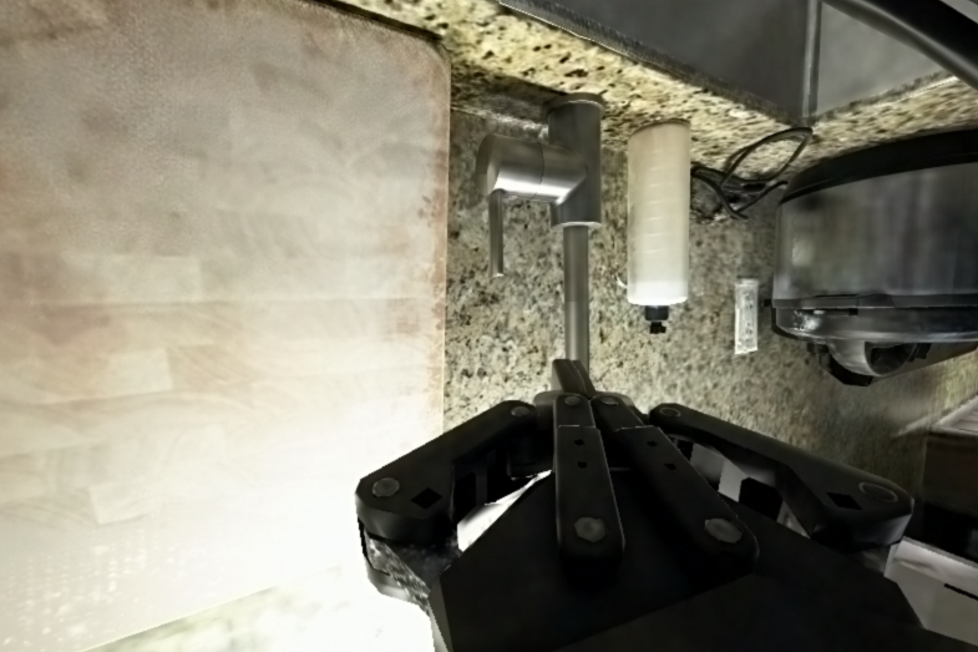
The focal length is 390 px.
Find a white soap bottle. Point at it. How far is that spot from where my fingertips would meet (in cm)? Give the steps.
Where the fingertips would meet: at (567, 381), depth ≈ 17.1 cm
White soap bottle: at (660, 167), depth ≈ 37.7 cm
Ahead = object depth − fingertip depth = 37.7 − 17.1 = 20.6 cm
Right of the fingertips ≈ 12.8 cm
Down from the fingertips ≈ -19.0 cm
Total distance = √(ahead² + right² + down²) = √(20.6² + 12.8² + (-19.0)²) = 30.8 cm
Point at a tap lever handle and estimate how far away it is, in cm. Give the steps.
Position in the image: (505, 172)
Opposite edges: (488, 270), (514, 138)
Apparent size = √((514 − 488)² + (270 − 138)²) = 135 px
Actual size ≈ 10.3 cm
Depth = focal length × actual size / apparent size = 390 × 10.3 / 135 = 29.8 cm
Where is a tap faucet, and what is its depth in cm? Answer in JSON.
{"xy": [566, 185], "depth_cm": 32.6}
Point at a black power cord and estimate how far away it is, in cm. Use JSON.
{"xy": [758, 183], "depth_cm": 54.7}
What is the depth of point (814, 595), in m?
0.041
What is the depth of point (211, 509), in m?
0.251
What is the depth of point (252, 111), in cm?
20.8
